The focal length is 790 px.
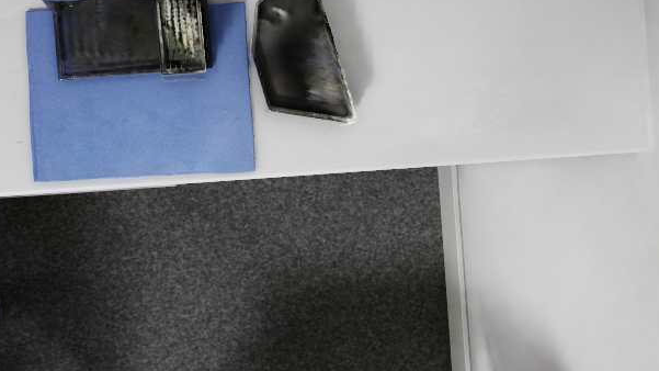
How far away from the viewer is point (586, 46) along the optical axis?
3.391 ft

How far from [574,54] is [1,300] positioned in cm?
134.6

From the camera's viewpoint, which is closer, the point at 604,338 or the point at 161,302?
the point at 604,338

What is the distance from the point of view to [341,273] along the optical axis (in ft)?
6.199

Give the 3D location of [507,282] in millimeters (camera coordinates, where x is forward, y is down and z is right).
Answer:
(1582, 195, 357)

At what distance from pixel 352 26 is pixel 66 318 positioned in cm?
112.9

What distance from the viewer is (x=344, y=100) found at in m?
0.939

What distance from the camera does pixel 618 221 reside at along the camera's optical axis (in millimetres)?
1144

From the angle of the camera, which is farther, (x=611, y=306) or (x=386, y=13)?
(x=611, y=306)

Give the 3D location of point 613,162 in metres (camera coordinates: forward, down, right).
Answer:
(1.147, -0.033, 0.415)

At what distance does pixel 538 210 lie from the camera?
141.1 cm

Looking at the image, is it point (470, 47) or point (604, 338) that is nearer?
point (470, 47)

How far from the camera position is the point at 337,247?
188.8 cm

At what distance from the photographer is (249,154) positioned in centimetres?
95.3

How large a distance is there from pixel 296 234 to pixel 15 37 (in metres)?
1.038

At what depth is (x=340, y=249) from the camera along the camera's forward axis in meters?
1.889

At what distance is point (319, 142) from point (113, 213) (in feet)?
3.166
